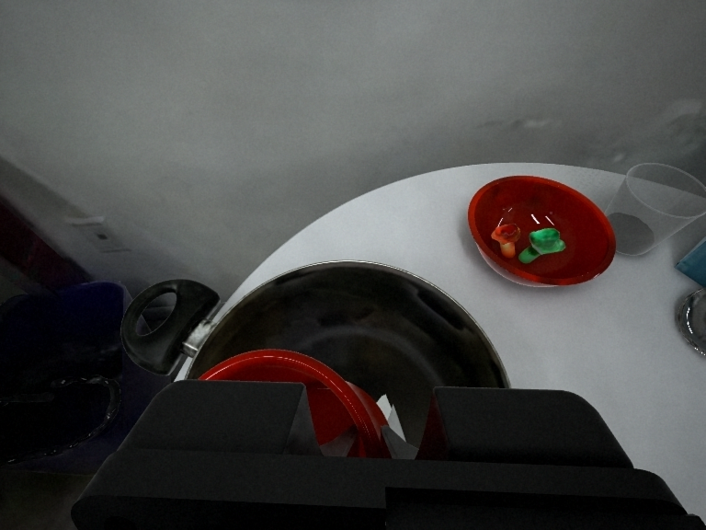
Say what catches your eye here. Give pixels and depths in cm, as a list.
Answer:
- clear cup (637, 215): 42.2 cm

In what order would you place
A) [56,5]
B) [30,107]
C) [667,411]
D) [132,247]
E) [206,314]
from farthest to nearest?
[132,247] → [30,107] → [56,5] → [667,411] → [206,314]

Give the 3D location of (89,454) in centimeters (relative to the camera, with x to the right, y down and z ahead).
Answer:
(-54.9, 39.4, 77.0)

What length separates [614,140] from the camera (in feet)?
2.627

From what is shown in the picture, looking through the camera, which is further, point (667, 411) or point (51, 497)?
point (51, 497)

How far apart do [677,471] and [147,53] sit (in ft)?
2.764

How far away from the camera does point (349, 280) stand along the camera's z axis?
35.8 cm

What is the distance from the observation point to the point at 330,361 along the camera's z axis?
387 mm

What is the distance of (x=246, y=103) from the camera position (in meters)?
0.660

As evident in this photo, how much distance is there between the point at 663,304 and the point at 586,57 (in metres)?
0.459

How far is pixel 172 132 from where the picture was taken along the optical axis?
695mm

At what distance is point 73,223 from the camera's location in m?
0.867

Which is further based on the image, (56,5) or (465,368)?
(56,5)

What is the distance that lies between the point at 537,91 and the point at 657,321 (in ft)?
1.544

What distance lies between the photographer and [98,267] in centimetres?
101.4

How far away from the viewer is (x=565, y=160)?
83.7cm

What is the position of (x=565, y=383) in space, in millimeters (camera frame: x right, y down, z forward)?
(221, 123, 384)

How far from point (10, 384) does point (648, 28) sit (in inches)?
56.80
